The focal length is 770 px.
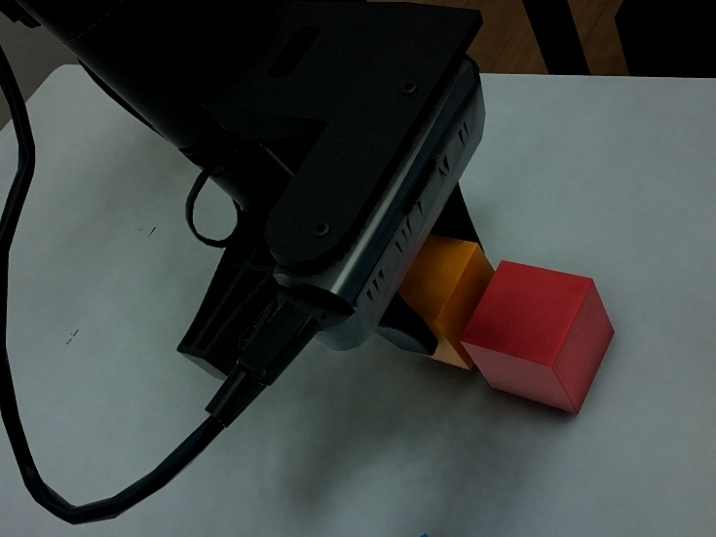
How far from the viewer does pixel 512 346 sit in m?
0.29

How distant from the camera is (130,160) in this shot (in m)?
0.59

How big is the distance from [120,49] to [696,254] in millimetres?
240

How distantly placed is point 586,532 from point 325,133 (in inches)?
6.96

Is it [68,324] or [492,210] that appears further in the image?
[68,324]

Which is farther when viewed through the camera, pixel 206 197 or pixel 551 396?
pixel 206 197

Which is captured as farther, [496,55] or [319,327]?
[496,55]

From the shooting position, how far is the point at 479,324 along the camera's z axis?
30.4cm

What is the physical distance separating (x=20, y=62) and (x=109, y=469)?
1.22m

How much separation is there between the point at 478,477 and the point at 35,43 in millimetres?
1388

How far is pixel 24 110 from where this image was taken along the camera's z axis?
22.2 centimetres

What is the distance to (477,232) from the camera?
1.268 ft

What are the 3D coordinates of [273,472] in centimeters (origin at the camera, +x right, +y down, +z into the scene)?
(-3.9, 9.4, 35.7)

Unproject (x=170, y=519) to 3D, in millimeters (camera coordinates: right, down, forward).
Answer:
(-89, 120, 368)

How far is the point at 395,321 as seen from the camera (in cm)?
29.5

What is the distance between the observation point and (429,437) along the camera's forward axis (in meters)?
0.33

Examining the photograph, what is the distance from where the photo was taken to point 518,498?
29.7cm
